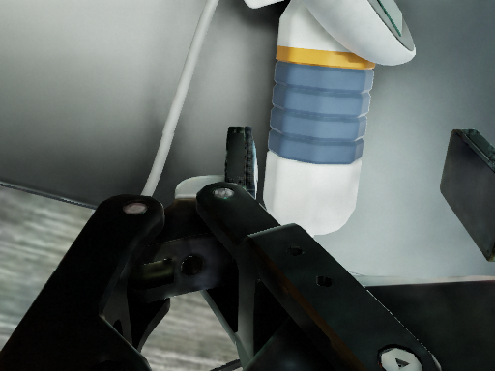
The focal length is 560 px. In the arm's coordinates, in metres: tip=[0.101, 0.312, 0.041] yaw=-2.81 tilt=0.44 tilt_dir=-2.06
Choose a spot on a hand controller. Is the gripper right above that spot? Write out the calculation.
Hand controller: pixel (330, 152)
Spot straight below the gripper: (327, 146)
Offset right in the picture ≈ 0.000 m
Offset up in the picture ≈ -0.002 m
Picture right, in the arm's axes = (cos(yaw), sin(yaw)) = (cos(-2.81), sin(-2.81)) = (-0.946, -0.326)
Picture up, in the arm's axes = (-sin(yaw), cos(yaw)) = (0.326, -0.946)
Move = offset right × picture right + offset up × picture up = 0.000 × (-0.946, -0.326) + (-0.002) × (0.326, -0.946) = (-0.001, 0.002) m
New position = tip + move = (0.101, 0.312) + (-0.001, 0.002) = (0.100, 0.314) m
Distance to move = √((-0.001)² + 0.002²) = 0.002 m
Lined up (within 0.02 m)? 0.002 < 0.02, so yes
